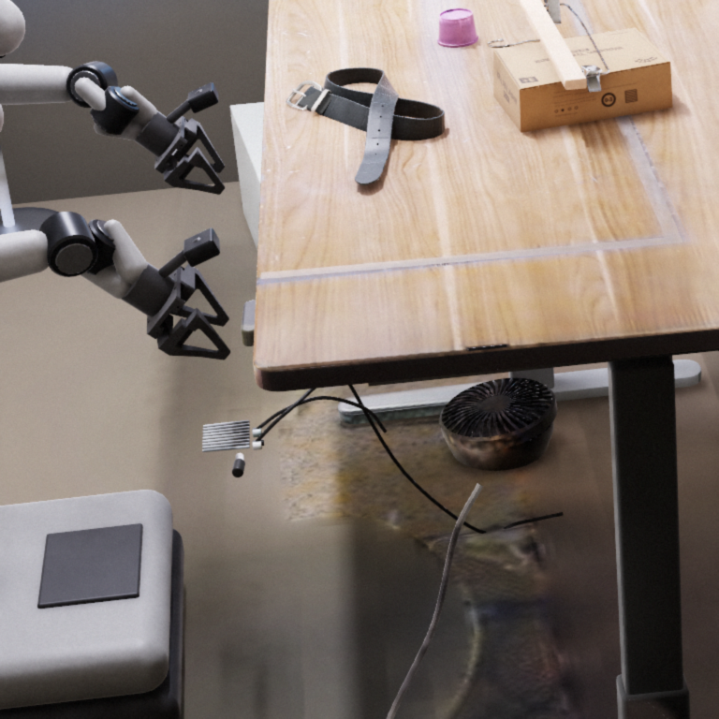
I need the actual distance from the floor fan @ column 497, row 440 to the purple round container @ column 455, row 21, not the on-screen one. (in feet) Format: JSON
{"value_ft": 2.8}

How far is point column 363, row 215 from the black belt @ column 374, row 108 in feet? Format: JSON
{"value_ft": 0.9}

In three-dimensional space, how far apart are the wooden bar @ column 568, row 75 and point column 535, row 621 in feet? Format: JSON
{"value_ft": 3.2}

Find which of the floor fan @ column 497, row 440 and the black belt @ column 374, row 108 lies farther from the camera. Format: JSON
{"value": "floor fan"}

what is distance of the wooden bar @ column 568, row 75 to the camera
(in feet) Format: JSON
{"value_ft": 8.9}

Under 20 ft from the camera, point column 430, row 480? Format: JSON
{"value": true}

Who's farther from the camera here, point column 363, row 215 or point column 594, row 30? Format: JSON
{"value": "point column 594, row 30"}

